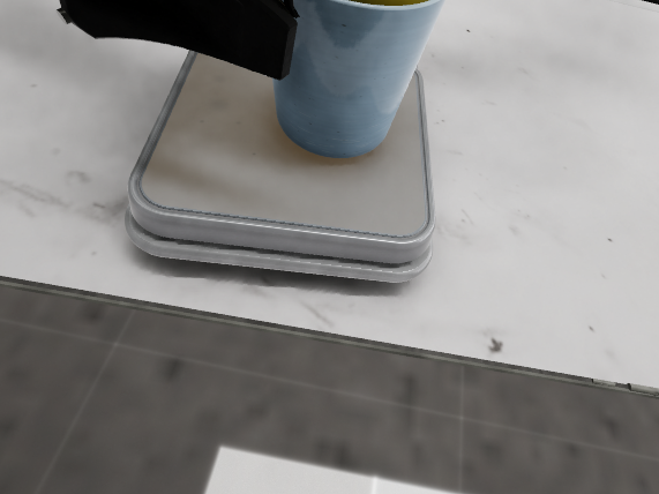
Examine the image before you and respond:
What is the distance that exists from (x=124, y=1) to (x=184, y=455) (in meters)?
0.139

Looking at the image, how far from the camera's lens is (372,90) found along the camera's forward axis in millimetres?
176

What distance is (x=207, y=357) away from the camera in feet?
0.324

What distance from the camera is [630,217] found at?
10.68 inches

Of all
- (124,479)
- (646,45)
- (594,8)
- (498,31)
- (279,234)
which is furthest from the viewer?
(594,8)

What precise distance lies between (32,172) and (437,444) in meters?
0.240

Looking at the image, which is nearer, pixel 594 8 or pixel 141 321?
pixel 141 321

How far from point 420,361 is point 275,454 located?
3.7 cm

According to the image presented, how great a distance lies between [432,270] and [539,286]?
0.061m

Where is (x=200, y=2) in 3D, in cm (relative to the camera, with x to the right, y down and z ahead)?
(-3.9, -7.5, 13.7)

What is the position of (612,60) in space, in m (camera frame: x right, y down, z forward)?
(0.265, -0.175, 0.383)

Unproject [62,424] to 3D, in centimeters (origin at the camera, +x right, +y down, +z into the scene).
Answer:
(-4.9, 3.3, 8.9)

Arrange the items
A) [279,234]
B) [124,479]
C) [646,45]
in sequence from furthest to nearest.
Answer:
1. [646,45]
2. [279,234]
3. [124,479]

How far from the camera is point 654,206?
0.280 m

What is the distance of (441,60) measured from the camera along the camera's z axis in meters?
0.345

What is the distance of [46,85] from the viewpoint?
275 mm

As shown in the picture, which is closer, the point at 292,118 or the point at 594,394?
the point at 594,394

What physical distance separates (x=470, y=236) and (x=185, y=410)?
19.4 centimetres

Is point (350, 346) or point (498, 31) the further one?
point (498, 31)

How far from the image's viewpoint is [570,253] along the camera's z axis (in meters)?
0.249

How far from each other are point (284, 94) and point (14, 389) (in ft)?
0.469

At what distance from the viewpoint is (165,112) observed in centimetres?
22.2

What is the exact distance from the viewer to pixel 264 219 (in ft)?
0.633
